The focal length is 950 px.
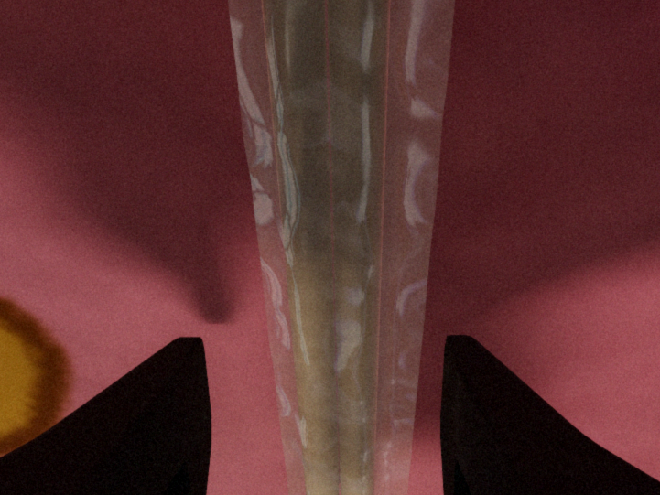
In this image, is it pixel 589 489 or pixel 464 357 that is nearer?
pixel 589 489

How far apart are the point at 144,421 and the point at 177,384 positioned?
1.2 centimetres

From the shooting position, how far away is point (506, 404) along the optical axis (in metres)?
0.080

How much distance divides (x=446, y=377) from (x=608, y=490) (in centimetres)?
4.2

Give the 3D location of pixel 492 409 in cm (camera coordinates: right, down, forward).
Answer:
(1.4, 1.4, 7.9)

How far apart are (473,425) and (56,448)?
3.5cm

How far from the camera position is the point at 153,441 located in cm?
8.2

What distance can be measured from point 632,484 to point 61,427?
1.72 inches

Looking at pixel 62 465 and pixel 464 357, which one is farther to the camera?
pixel 464 357

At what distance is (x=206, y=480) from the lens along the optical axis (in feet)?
0.352

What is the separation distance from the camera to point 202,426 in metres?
0.105

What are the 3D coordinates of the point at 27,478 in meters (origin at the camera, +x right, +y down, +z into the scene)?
(-0.021, 0.016, 0.066)

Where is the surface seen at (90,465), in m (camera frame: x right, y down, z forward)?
(-0.017, 0.016, 0.068)

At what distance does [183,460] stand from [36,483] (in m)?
0.030

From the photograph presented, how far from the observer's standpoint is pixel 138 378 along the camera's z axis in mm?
89

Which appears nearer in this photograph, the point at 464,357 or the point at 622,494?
the point at 622,494

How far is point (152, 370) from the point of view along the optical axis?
92 mm

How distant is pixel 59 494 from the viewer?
6.3 cm

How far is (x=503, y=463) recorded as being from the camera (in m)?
0.069

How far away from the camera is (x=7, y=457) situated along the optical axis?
0.070 metres

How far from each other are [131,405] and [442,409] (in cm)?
4.1
